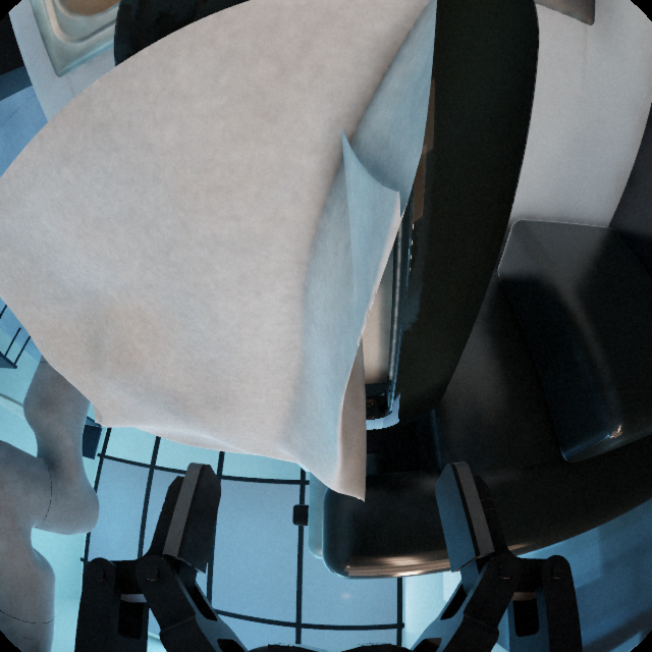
Q: Is point <124, 181> less than 2.8 cm out from the lens? (yes/no)
A: No
Q: Point <508, 305> is it farther from camera than the white sheet @ <193, 226>? (yes/no)
A: Yes
Q: Point <34, 226> is it farther from camera than point <93, 378>? (yes/no)
A: No
Q: distance camera point <136, 302>
A: Approx. 7.0 cm
Q: How long would a straight line from the white sheet @ <193, 226> to point <176, 297> be?
A: Approx. 2.1 cm
Q: does point <229, 448> exceed 9.4 cm in distance from the camera
(yes/no)
A: Yes
